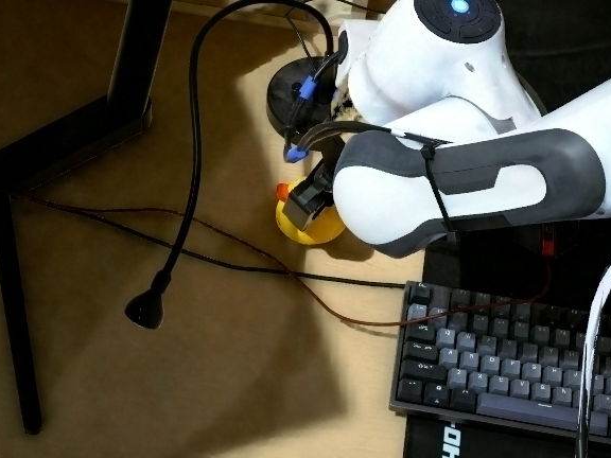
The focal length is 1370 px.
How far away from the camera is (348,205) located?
1017 mm

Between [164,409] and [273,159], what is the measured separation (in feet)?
1.02

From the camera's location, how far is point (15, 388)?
3.991 feet

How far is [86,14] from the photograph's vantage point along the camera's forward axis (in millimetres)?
1506

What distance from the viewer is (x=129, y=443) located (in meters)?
1.19

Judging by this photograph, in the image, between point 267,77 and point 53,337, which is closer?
point 53,337

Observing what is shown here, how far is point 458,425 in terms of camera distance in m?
1.23

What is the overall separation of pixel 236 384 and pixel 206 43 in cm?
43.0

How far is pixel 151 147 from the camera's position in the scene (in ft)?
4.59

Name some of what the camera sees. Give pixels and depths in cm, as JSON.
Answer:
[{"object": "black gooseneck desk lamp", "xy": [138, 310], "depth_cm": 111.4}]

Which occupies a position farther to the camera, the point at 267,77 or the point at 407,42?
the point at 267,77

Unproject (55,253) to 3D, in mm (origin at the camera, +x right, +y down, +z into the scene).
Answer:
(-239, 24, 1308)

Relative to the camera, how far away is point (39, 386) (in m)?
1.22

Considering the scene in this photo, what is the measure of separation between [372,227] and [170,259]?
0.19 m

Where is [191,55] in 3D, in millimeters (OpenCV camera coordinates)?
(-97, -147, 1158)

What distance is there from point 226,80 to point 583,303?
1.466 ft

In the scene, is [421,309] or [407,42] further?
[421,309]

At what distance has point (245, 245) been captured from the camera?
1333mm
